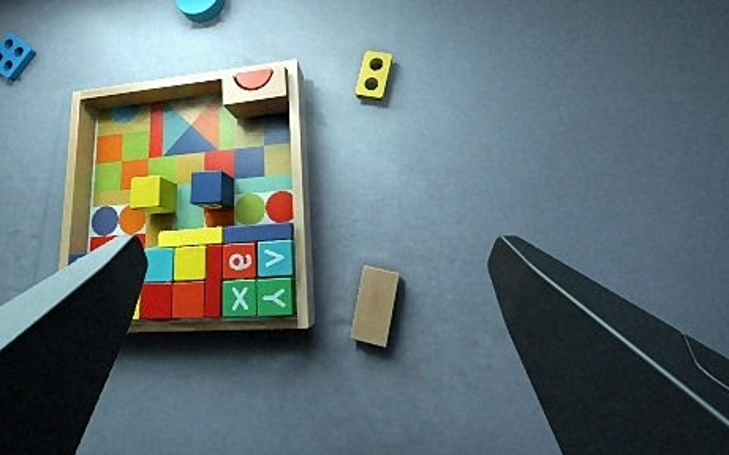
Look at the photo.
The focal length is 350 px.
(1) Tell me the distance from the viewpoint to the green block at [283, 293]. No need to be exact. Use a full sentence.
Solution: The camera is separated from the green block at [283, 293] by 28 centimetres.
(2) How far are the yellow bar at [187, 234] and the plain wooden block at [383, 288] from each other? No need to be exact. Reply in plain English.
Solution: Straight-line distance, the yellow bar at [187, 234] to the plain wooden block at [383, 288]: 17 centimetres.
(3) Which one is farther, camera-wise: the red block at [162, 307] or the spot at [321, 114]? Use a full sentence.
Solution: Between the red block at [162, 307] and the spot at [321, 114], the more distant from the lens is the spot at [321, 114].
